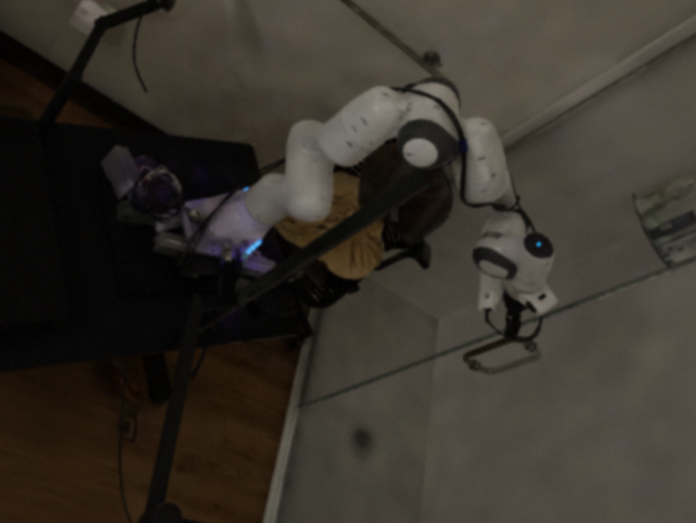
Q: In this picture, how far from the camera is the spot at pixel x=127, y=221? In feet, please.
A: 5.4
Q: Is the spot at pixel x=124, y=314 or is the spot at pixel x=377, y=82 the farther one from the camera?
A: spot at pixel x=377, y=82
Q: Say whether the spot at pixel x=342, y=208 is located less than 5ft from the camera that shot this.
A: Nope
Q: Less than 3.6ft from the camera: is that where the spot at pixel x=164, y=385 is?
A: Nope
